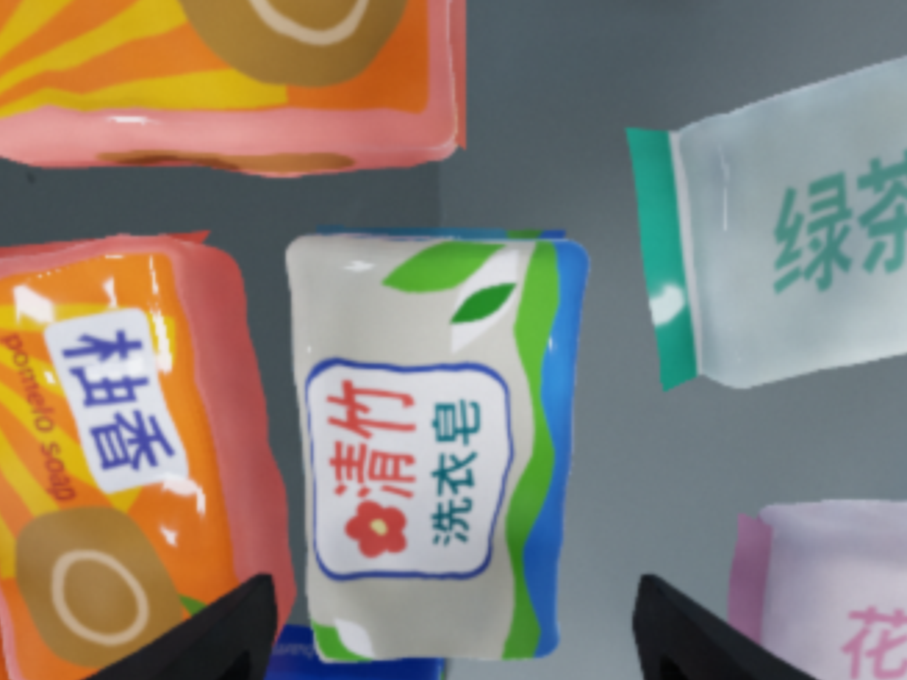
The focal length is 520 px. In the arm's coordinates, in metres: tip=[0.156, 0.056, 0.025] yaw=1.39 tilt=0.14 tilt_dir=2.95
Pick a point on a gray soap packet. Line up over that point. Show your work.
Gray soap packet: pixel (398, 559)
Spot straight below the gripper: (455, 553)
Gap right in the picture ≈ -0.015 m
Gap up in the picture ≈ -0.003 m
Picture right, in the arm's axes = (cos(yaw), sin(yaw)) = (cos(1.39), sin(1.39)) = (0.180, 0.984)
Picture up, in the arm's axes = (-sin(yaw), cos(yaw)) = (-0.984, 0.180)
Move = gap right × picture right + gap up × picture up = -0.015 × (0.180, 0.984) + (-0.003) × (-0.984, 0.180) = (0.000, -0.015) m
Goal = tip + move = (0.156, 0.056) + (0.000, -0.015) = (0.156, 0.041) m
Distance to move = √(0.000² + (-0.015)²) = 0.015 m
Lined up before moving (within 0.02 m)? 0.015 < 0.02, so yes
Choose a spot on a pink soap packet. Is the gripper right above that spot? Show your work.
Pink soap packet: pixel (825, 592)
Spot straight below the gripper: (455, 553)
Gap right in the picture ≈ 0.096 m
Gap up in the picture ≈ -0.012 m
Picture right, in the arm's axes = (cos(yaw), sin(yaw)) = (cos(1.39), sin(1.39)) = (0.180, 0.984)
Picture up, in the arm's axes = (-sin(yaw), cos(yaw)) = (-0.984, 0.180)
Move = gap right × picture right + gap up × picture up = 0.096 × (0.180, 0.984) + (-0.012) × (-0.984, 0.180) = (0.029, 0.092) m
Goal = tip + move = (0.156, 0.056) + (0.029, 0.092) = (0.185, 0.148) m
Distance to move = √(0.029² + 0.092²) = 0.096 m
Lined up (within 0.02 m)? 0.096 ≥ 0.02, so no
